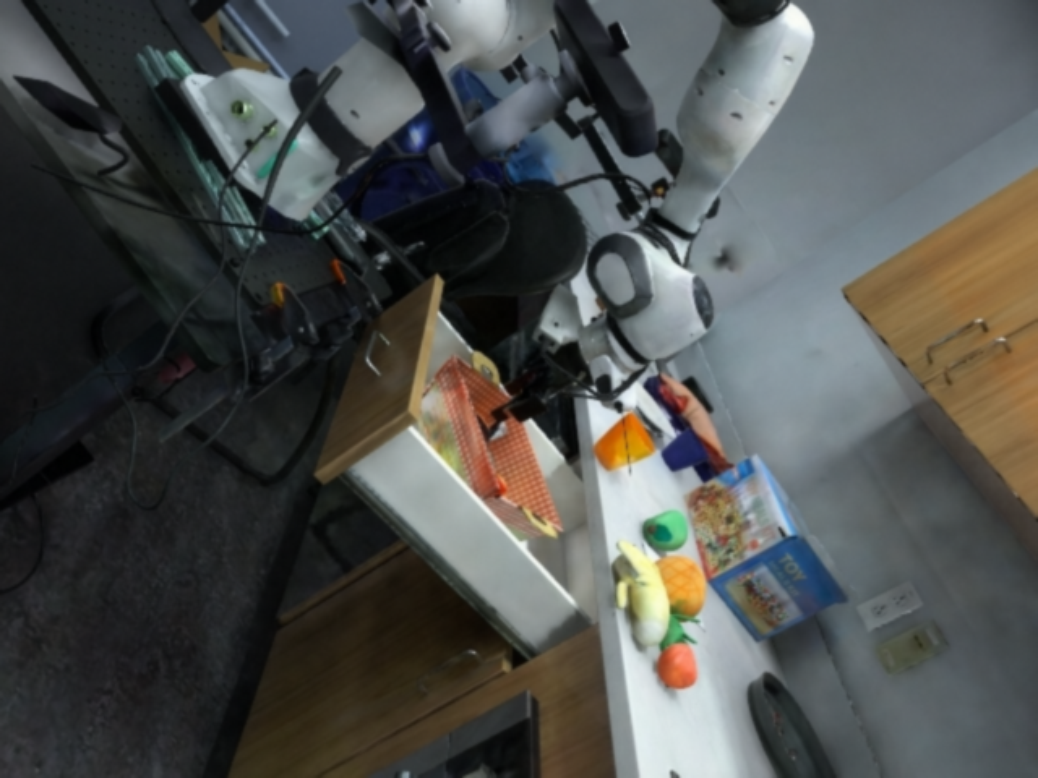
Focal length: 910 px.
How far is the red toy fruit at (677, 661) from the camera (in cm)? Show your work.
Physical size ≈ 5.5 cm
Endpoints: (677, 643), (677, 688)
Size in pixels = 688 - 643 = 45 px
Depth = focal length * physical size / size in pixels = 910 * 5.5 / 45 = 111.2 cm
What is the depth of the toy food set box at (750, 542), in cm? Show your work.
Physical size ≈ 33.0 cm
Endpoints: (708, 481), (803, 618)
Size in pixels = sqrt((803 - 708)^2 + (618 - 481)^2) = 167 px
Depth = focal length * physical size / size in pixels = 910 * 33.0 / 167 = 179.8 cm
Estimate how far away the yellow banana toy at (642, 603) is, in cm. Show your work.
Physical size ≈ 14.3 cm
Endpoints: (625, 541), (655, 646)
Size in pixels = sqrt((655 - 625)^2 + (646 - 541)^2) = 109 px
Depth = focal length * physical size / size in pixels = 910 * 14.3 / 109 = 119.4 cm
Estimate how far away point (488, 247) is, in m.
2.069
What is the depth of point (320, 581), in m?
1.809
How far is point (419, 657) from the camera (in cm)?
140.9
